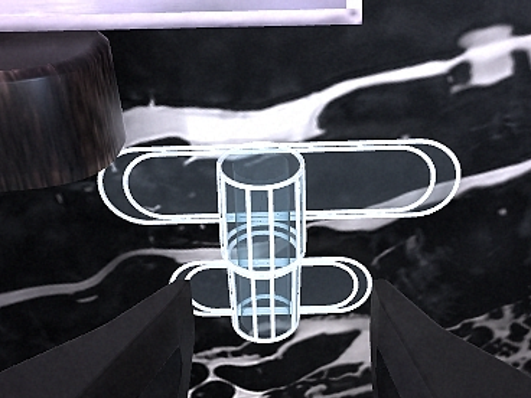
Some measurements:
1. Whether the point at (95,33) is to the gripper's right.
No
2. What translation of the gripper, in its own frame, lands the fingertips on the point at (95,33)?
Left: 3.6 centimetres; up: 5.0 centimetres; forward: 2.0 centimetres
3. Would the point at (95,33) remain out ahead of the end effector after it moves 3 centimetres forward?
No
